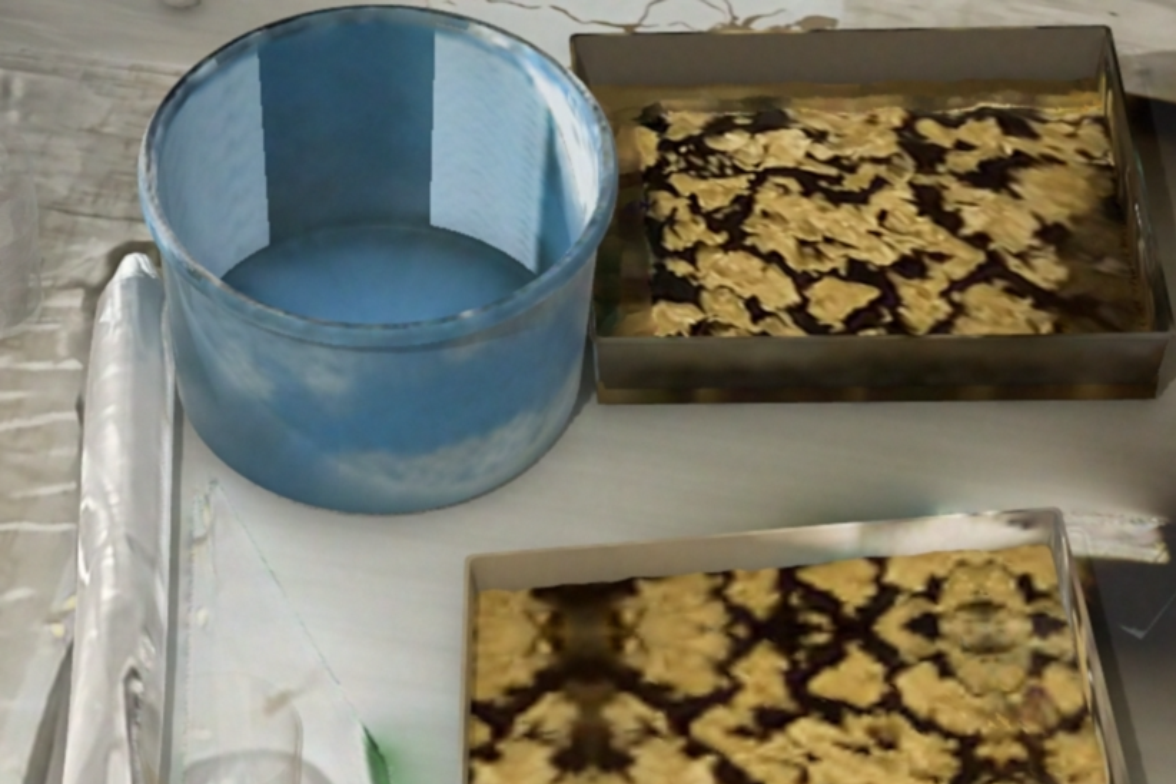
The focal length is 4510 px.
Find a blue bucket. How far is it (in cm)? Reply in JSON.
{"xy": [442, 172], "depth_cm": 254.6}
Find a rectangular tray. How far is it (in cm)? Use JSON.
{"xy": [796, 727], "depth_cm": 232.7}
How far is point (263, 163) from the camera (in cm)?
251.6
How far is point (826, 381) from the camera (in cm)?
249.6
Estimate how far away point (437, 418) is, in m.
2.378
